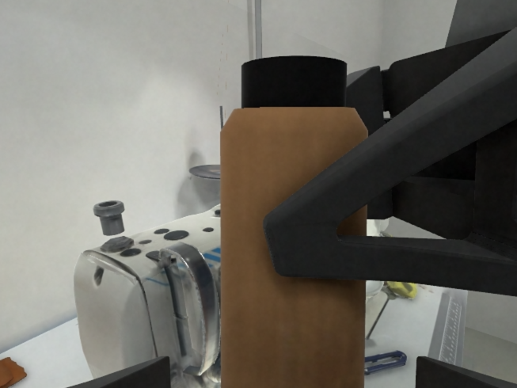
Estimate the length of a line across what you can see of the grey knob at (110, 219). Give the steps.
Real size ≈ 2.3 cm
Edge pixels: (107, 201), (113, 235)
Size in pixels = √((113 − 107)² + (235 − 201)²) = 35 px
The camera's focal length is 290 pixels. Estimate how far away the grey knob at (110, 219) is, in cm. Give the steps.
Depth = focal length × real size / size in pixels = 290 × 2.3 / 35 = 19.1 cm
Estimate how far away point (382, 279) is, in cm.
7.0
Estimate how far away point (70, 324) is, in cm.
44.4
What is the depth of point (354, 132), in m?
0.07
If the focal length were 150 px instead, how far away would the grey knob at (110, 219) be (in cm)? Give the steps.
Depth = focal length × real size / size in pixels = 150 × 2.3 / 35 = 9.9 cm
